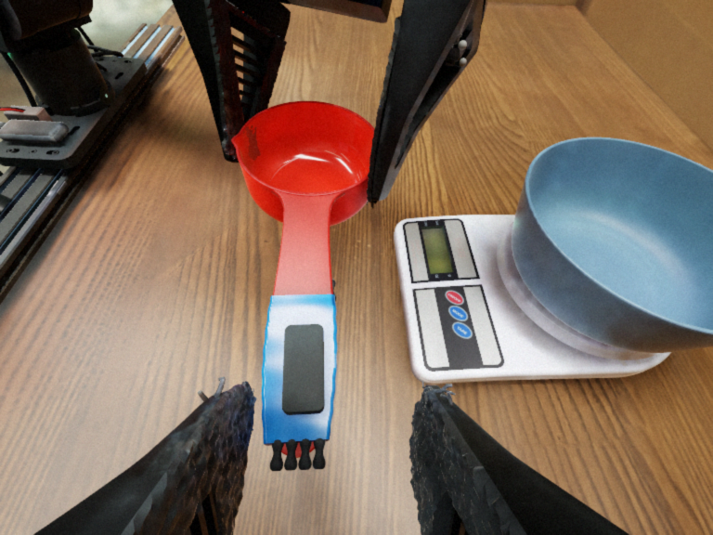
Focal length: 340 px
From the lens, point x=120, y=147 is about 38.7 cm away.
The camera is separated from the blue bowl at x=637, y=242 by 29.0 cm.
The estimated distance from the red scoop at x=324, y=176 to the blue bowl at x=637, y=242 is 27.6 cm.
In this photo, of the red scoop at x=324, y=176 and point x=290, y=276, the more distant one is the red scoop at x=324, y=176.
